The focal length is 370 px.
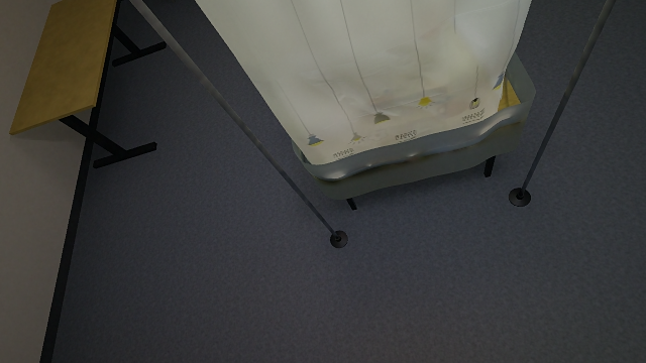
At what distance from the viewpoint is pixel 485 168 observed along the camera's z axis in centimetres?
226.0

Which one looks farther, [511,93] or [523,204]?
[523,204]

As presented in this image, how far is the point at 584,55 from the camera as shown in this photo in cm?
116.9

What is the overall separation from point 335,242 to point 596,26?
1.729 m

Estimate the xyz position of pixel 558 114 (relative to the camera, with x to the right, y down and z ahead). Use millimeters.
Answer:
(929, -265, 1443)

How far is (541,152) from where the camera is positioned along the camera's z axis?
67.19 inches

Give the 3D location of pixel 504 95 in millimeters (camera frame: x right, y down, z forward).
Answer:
(838, -399, 1695)

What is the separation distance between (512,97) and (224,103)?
130.2 centimetres

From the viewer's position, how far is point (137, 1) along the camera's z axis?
809mm

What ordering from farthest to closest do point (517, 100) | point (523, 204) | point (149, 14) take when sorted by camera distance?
1. point (523, 204)
2. point (517, 100)
3. point (149, 14)

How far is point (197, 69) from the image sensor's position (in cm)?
100.1

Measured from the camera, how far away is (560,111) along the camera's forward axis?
4.674ft

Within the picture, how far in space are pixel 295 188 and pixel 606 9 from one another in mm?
1234

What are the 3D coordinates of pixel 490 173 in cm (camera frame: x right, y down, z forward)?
(103.5, -4.7, 227.0)

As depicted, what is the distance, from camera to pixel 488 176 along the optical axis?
2.304m

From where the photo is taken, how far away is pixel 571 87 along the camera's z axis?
1299 mm

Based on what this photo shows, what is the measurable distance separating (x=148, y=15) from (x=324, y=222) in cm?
144.8

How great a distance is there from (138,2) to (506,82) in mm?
1563

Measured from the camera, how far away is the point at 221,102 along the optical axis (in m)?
1.120

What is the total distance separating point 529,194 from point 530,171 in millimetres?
358

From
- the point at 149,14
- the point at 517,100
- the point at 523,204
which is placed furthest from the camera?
the point at 523,204

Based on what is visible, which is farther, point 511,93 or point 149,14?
point 511,93

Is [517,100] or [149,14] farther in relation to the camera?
[517,100]
